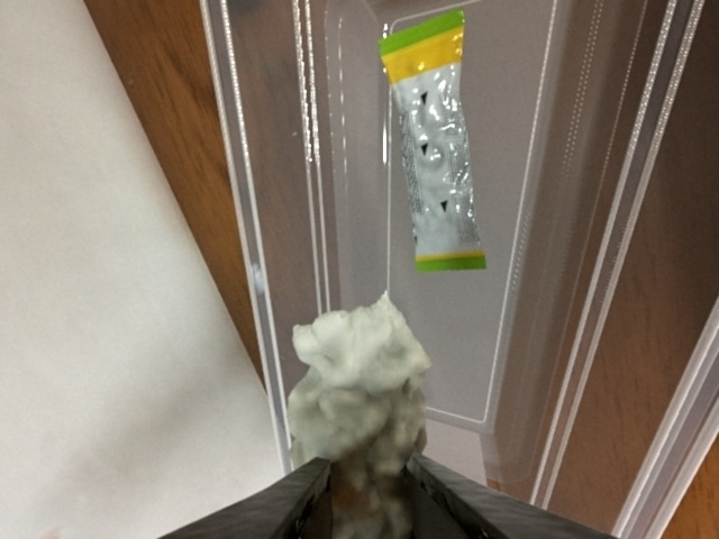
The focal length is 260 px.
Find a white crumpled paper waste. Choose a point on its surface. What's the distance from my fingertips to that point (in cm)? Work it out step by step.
Where the fingertips would meet: pixel (370, 477), depth ≈ 6.6 cm
White crumpled paper waste: pixel (361, 383), depth ≈ 6.1 cm
Forward = object depth − fingertip depth = 6.1 − 6.6 = -0.5 cm
Right of the fingertips ≈ -0.3 cm
Down from the fingertips ≈ -2.7 cm
Distance = √(forward² + right² + down²) = √((-0.5)² + (-0.3)² + (-2.7)²) = 2.8 cm
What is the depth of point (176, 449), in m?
0.216
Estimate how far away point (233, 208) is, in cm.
23.8
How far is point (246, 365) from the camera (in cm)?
29.0
